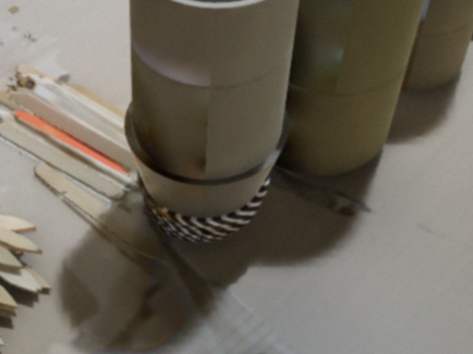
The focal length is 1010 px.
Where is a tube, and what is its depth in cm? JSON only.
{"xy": [182, 16], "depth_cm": 44.0}
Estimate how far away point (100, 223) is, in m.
0.58
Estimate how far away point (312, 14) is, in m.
0.52
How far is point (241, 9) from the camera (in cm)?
43.5
